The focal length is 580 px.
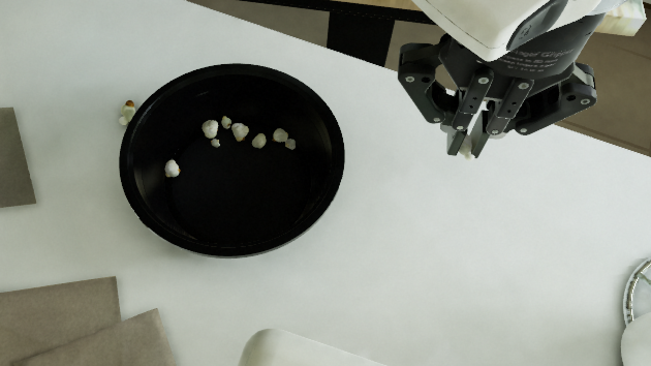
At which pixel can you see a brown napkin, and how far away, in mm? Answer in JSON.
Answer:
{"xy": [71, 310], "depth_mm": 451}

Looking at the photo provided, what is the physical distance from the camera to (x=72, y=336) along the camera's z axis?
0.441 m

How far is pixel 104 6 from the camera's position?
1.988 ft

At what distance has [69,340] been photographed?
17.30 inches

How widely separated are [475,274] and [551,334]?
0.246ft

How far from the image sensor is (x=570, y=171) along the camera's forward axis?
54.3 cm

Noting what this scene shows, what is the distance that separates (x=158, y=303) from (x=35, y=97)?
24.3 centimetres

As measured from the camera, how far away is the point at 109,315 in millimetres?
451

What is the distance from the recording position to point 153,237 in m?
0.486

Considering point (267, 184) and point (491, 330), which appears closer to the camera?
point (491, 330)

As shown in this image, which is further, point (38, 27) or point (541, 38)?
point (38, 27)

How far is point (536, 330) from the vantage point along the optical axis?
18.43 inches

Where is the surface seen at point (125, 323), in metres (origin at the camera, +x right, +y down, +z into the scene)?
(-0.155, 0.109, 0.447)

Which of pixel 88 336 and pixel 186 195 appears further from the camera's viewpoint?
pixel 186 195

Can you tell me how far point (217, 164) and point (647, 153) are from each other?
133.1 centimetres

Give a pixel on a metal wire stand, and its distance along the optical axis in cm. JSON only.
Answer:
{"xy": [626, 306], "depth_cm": 47.6}

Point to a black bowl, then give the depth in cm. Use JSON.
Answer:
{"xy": [221, 210], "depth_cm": 49.7}

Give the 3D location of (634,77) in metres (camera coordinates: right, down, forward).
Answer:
(0.860, -0.294, 1.596)

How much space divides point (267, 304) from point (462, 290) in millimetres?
163

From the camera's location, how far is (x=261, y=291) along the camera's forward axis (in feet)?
1.541
